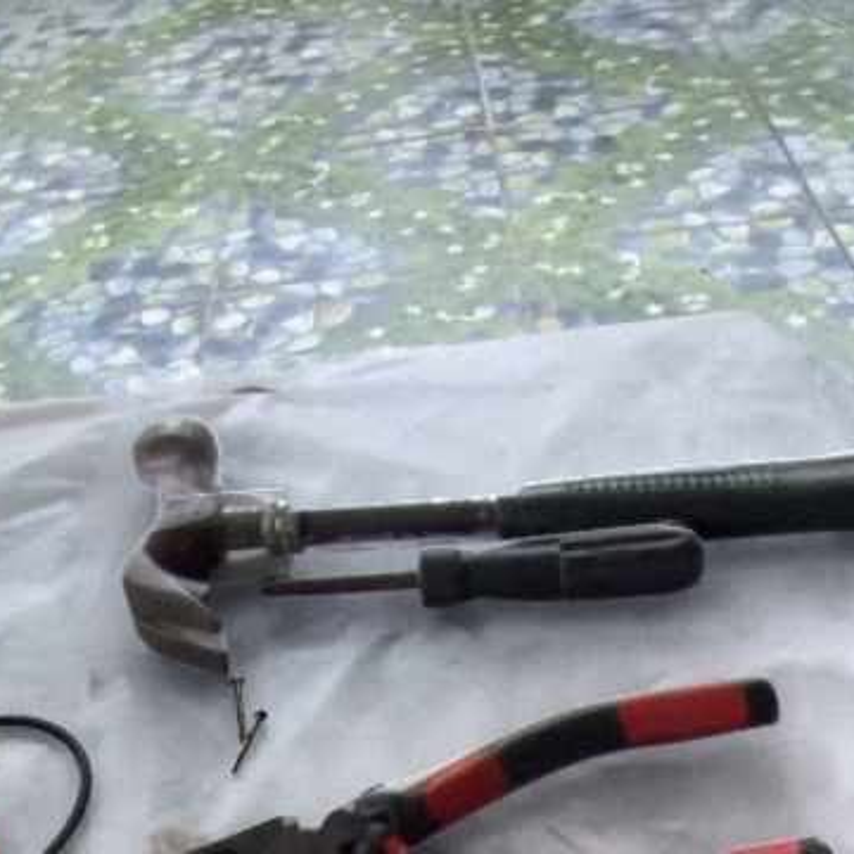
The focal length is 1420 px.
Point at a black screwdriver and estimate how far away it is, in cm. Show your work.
Position in the image: (572, 561)
Edges: (261, 591), (704, 557)
Apparent span = √((704 − 261)² + (591 − 557)²) = 444 px
True span ≈ 13.9 cm
Distance from the camera = focal length × true span / apparent span = 1420 × 13.9 / 444 = 44.5 cm
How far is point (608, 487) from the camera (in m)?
0.454
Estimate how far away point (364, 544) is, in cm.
45.9
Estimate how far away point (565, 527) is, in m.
0.453
